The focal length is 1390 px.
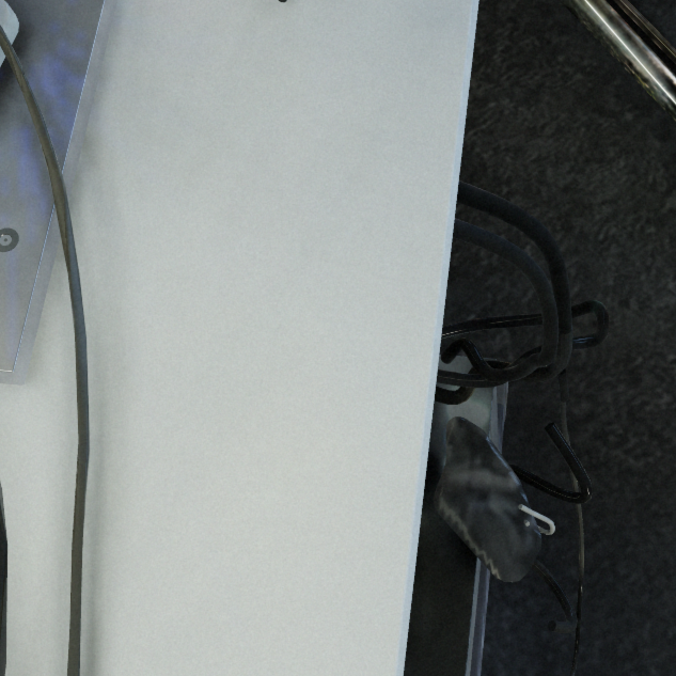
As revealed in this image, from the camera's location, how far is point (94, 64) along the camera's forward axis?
0.664 m

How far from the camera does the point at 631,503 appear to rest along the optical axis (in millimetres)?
1326

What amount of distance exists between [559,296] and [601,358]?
1.907 feet

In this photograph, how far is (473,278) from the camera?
1447mm

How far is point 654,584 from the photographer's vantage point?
129.1cm

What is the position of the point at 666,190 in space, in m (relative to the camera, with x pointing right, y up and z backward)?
(0.348, 0.156, -1.463)

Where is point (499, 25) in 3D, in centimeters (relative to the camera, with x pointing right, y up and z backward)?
(18.2, 35.3, -157.6)

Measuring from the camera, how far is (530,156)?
150.0cm

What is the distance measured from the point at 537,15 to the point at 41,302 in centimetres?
107.8

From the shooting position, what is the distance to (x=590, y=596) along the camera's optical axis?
4.243 ft

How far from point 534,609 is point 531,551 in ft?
1.329

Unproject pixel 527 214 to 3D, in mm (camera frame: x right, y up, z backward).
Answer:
(99, 65, -729)

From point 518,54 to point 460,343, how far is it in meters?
0.690

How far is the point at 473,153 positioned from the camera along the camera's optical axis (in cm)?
150.9

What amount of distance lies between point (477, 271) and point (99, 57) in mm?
822

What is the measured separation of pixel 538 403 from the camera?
1380 mm

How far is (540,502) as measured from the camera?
1.337 meters
